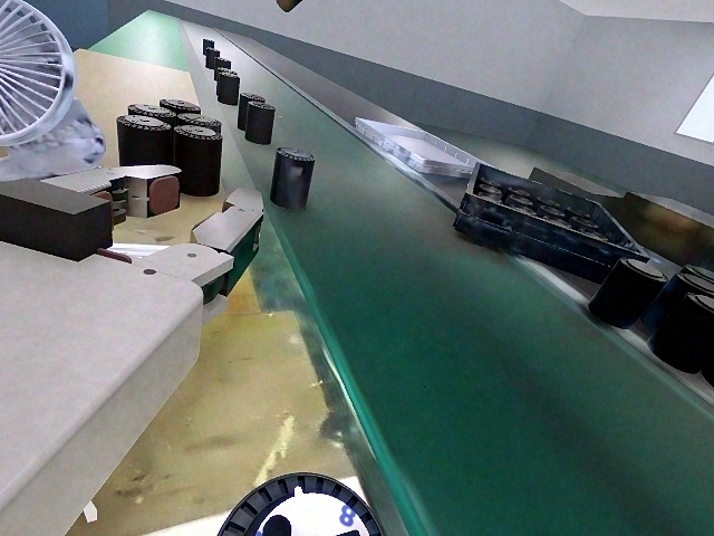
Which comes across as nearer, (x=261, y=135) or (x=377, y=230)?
(x=377, y=230)

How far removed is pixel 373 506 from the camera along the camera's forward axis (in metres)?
0.22

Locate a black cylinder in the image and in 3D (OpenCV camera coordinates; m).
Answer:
[693, 336], at (0.396, 0.080, 0.424)

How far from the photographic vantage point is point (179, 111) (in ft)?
1.92

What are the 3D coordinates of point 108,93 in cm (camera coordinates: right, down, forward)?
(-57.9, -40.8, 86.4)

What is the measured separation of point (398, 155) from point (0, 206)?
0.98 m

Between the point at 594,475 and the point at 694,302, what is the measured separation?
0.902ft

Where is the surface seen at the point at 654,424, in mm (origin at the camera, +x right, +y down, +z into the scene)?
(301, 158, 365)

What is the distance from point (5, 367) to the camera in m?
0.11

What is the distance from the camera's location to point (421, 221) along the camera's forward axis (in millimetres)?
696

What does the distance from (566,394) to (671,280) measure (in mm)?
284

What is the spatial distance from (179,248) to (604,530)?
1.115 feet

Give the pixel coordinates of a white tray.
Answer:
(426, 144)

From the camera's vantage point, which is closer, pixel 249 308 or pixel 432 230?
pixel 249 308

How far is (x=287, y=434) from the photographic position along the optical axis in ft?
0.81

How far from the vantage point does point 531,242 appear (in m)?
0.63

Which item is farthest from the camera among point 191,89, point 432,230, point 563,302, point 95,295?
point 191,89

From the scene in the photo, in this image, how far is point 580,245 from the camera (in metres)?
0.60

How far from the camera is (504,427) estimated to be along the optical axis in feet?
1.03
